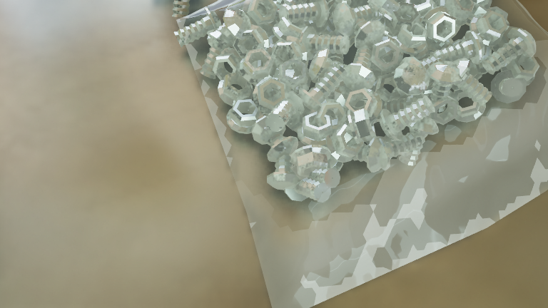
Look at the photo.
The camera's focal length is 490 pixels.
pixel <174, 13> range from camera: 0.160m
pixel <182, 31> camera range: 0.155m
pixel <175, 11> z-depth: 0.160m
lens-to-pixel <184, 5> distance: 0.159m
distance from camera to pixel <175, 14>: 0.160m
